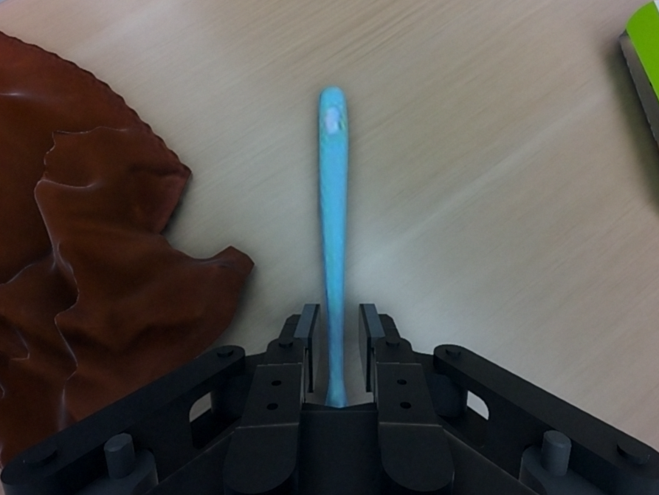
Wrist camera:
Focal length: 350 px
how much further back is the blue toothbrush at column 331, row 193 compared to the surface at column 60, row 468
(in cm)
Answer: by 10.1 cm
how much further back is the surface at column 455, row 7 compared to the surface at column 452, row 439
(in cm)
Answer: by 13.0 cm
how much further back is the surface at column 601, row 8 compared to the surface at column 263, row 350
(in cm)
Answer: by 3.7 cm
What is the depth value of the surface at column 62, row 102 in cm?
Answer: Estimated at 18.6 cm.
Q: distance between the blue toothbrush at column 331, row 193 and the surface at column 455, row 7 in cm?
Answer: roughly 13.7 cm
distance from camera to the surface at column 295, row 202 in cm?
Answer: It's roughly 18.0 cm from the lens.
How far is the surface at column 62, row 102 located from the surface at column 601, row 8 in cm?
Answer: Close to 29.8 cm.
